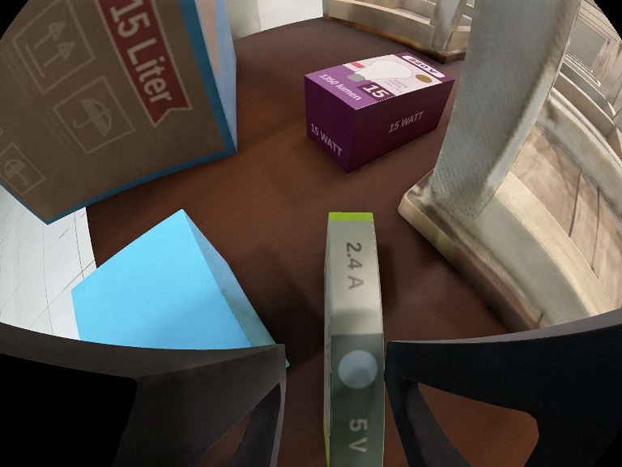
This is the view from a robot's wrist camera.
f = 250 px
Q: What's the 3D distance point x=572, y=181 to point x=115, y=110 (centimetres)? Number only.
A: 49.2
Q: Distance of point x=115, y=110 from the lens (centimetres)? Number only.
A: 14.3
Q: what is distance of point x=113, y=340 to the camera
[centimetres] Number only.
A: 8.2
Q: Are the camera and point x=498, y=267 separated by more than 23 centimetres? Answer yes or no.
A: No
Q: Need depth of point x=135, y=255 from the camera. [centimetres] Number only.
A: 10.2
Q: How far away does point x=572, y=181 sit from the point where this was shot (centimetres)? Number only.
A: 19.2
